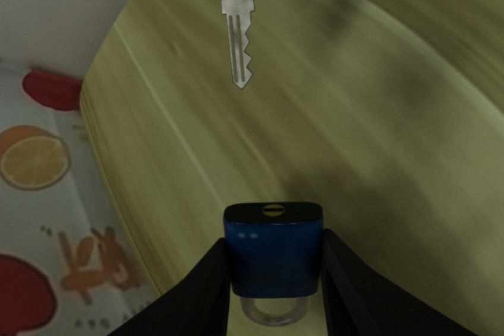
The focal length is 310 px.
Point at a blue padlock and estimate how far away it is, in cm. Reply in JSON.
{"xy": [280, 234], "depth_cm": 9.8}
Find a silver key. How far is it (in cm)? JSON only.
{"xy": [240, 5], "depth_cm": 7.3}
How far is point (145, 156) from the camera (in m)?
0.249
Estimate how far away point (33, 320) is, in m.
0.147
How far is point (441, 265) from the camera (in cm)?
12.7
